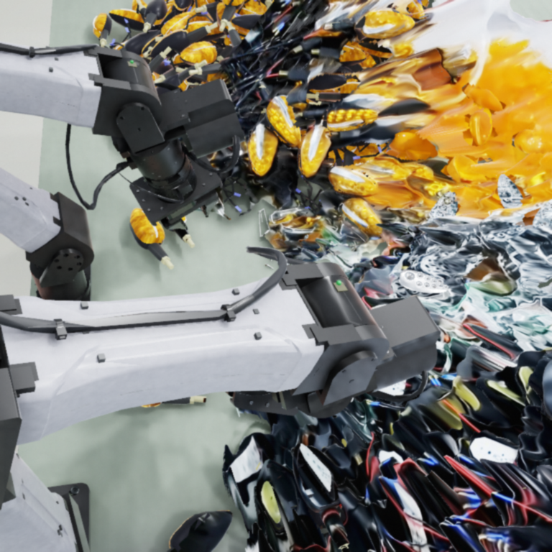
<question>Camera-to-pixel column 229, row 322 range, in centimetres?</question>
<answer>35</answer>
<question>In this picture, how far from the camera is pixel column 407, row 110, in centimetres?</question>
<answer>100</answer>
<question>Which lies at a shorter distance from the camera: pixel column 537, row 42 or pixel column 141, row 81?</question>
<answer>pixel column 141, row 81</answer>
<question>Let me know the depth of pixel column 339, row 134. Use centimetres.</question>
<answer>96</answer>
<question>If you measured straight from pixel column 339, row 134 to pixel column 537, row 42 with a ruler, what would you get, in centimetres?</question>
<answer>51</answer>
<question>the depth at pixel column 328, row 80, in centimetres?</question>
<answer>97</answer>
